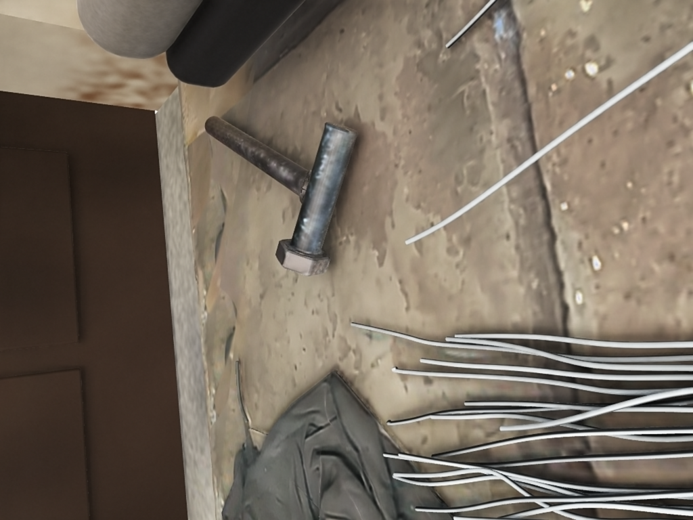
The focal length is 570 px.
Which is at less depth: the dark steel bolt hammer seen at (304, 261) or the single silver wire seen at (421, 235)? Between the dark steel bolt hammer seen at (304, 261) and the single silver wire seen at (421, 235), the one more in the foreground is the single silver wire.
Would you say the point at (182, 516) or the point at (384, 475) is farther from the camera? Between the point at (182, 516) and the point at (384, 475), the one lying at greater depth is the point at (182, 516).
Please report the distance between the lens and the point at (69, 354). The point at (69, 354) is at a depth of 37.0 inches.
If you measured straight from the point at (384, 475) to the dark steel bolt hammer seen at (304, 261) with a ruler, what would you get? The dark steel bolt hammer seen at (304, 261) lies at a distance from the point at (384, 475) of about 7.9 inches.
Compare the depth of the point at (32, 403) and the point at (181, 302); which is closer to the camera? Out of the point at (32, 403) and the point at (181, 302), closest to the camera is the point at (32, 403).
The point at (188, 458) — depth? In camera coordinates, the point at (188, 458) has a depth of 39.7 inches.
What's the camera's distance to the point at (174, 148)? The z-distance from the camera to the point at (174, 148) is 40.5 inches.
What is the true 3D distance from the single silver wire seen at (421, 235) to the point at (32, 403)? The distance of the single silver wire seen at (421, 235) from the point at (32, 403) is about 31.4 inches.
